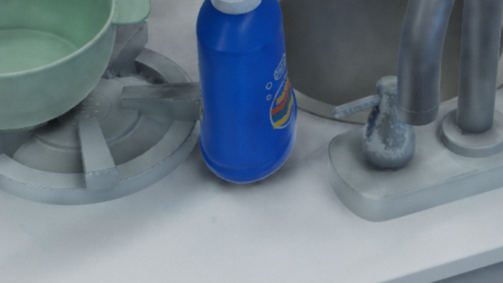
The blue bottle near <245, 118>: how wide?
Approx. 48 mm
